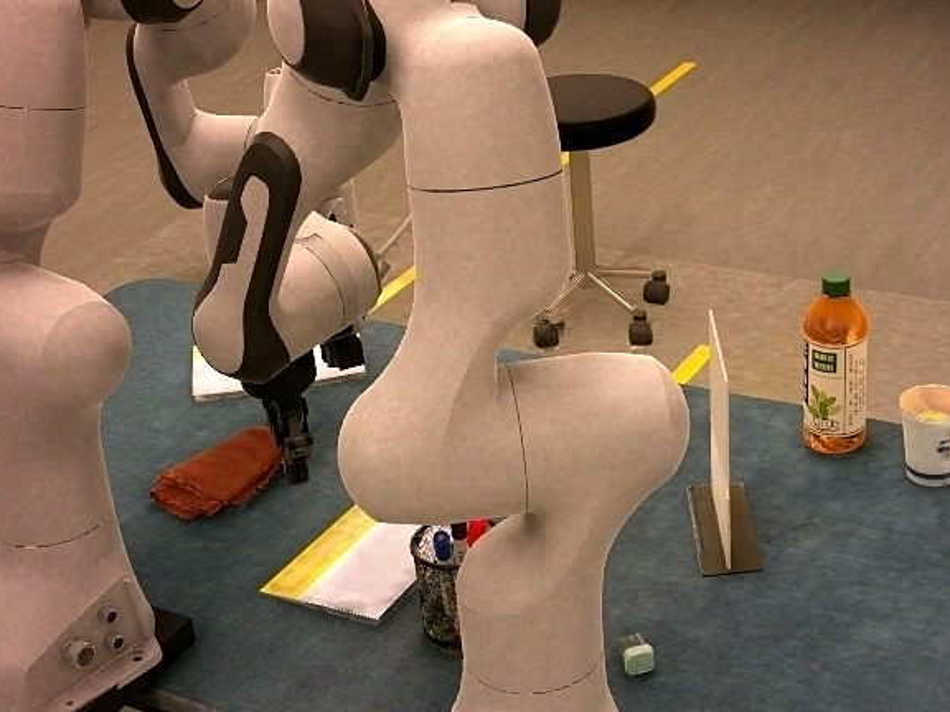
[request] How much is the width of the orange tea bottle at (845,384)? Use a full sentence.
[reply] The breadth of the orange tea bottle at (845,384) is about 0.07 m.
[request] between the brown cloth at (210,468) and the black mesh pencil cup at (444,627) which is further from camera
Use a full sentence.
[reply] Between the brown cloth at (210,468) and the black mesh pencil cup at (444,627), the greater distance from the camera belongs to the brown cloth.
